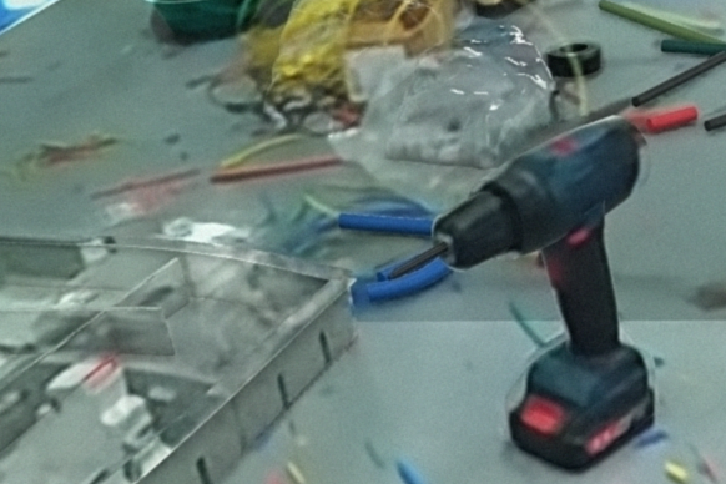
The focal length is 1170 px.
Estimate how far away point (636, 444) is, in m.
0.815
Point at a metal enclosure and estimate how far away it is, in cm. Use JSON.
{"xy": [150, 361], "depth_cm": 96.9}
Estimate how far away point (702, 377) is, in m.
0.874
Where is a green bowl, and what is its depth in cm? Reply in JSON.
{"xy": [187, 6], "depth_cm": 185.2}
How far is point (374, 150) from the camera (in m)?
1.356
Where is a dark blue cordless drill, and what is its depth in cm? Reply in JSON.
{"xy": [508, 223], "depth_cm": 71.2}
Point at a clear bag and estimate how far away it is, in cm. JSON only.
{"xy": [502, 77], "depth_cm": 133.4}
